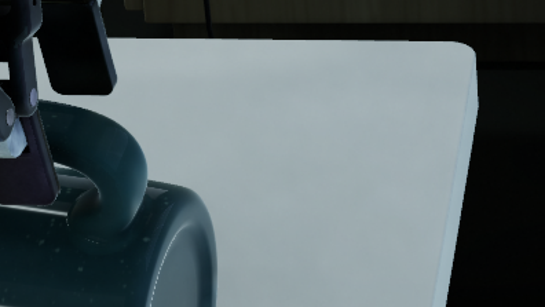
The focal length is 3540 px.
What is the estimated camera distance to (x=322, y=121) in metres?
1.38

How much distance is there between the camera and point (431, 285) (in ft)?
4.17

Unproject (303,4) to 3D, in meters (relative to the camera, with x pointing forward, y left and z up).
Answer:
(3.111, -0.027, 0.130)

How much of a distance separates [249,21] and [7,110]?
2066 mm

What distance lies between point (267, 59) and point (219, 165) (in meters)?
0.08

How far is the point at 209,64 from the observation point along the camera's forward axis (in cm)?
142.7

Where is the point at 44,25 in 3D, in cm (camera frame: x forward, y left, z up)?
(114.2, 7.3, 4.1)

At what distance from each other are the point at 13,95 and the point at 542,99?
202.3 cm

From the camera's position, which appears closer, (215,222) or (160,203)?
(160,203)

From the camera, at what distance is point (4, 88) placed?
1077mm

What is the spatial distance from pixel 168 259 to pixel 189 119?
23.6 cm

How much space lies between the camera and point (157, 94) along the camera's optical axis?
140.9 centimetres

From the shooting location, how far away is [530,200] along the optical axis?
2933mm

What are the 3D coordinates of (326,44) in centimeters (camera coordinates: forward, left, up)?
(143.4, -2.2, 4.4)

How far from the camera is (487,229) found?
2.90 m

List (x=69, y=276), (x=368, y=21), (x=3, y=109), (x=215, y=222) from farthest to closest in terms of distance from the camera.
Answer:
(x=368, y=21)
(x=215, y=222)
(x=69, y=276)
(x=3, y=109)

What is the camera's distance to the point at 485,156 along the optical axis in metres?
3.00

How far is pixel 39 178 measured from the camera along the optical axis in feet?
3.62

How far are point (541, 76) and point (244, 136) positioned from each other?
1.76m

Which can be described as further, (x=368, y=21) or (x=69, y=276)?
(x=368, y=21)

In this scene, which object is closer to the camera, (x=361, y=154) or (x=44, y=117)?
(x=44, y=117)

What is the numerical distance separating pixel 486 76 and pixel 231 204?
180.1cm

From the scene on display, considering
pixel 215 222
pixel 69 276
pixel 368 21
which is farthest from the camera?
pixel 368 21
